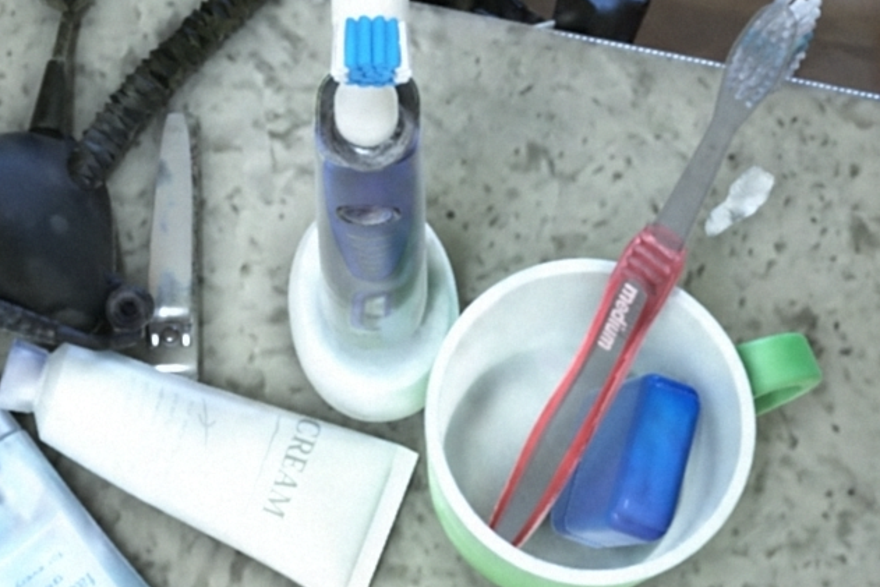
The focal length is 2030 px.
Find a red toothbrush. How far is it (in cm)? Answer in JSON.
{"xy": [587, 372], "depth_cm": 49.6}
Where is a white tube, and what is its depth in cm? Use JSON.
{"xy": [307, 526], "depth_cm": 53.5}
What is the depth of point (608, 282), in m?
0.477
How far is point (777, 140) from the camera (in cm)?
58.0
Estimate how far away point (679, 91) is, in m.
0.586
